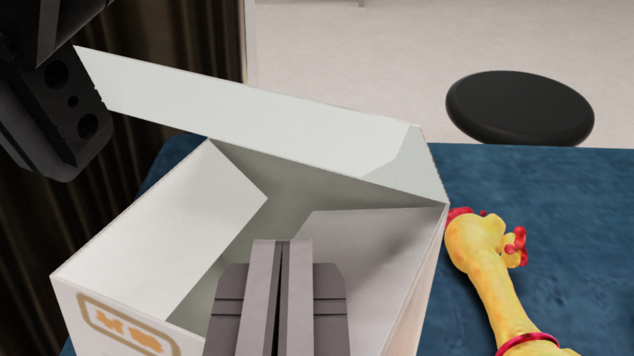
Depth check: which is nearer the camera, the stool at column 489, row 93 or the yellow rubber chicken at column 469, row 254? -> the yellow rubber chicken
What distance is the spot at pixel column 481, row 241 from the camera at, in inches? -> roughly 16.4 in
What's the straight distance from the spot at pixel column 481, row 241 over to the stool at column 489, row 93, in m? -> roughly 0.938 m
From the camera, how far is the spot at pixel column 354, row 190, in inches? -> roughly 8.3 in
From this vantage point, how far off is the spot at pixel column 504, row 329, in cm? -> roughly 36.1 cm
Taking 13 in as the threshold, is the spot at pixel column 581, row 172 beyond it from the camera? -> yes
